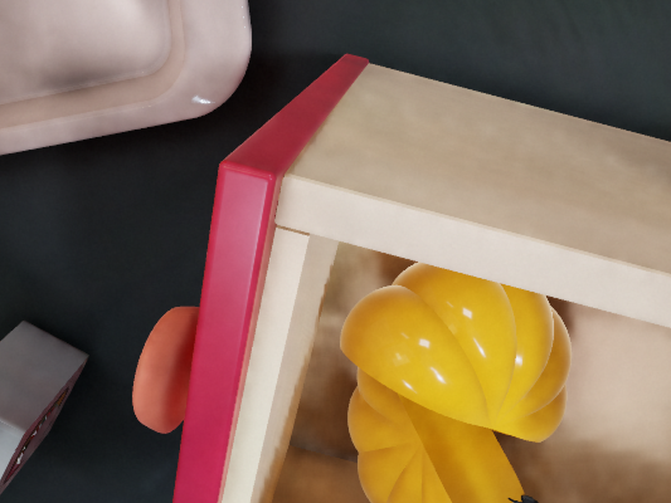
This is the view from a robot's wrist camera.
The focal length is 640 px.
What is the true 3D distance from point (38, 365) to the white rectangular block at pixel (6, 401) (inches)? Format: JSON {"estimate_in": 0.6}
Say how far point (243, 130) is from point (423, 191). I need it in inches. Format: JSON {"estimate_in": 3.9}
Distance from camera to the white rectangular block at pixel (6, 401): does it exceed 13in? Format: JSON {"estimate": false}
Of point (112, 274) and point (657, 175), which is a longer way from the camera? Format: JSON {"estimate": "point (112, 274)"}
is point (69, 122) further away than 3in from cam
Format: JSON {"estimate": true}
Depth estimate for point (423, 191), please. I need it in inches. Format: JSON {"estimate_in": 2.7}
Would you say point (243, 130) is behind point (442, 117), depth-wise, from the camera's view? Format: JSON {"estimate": true}
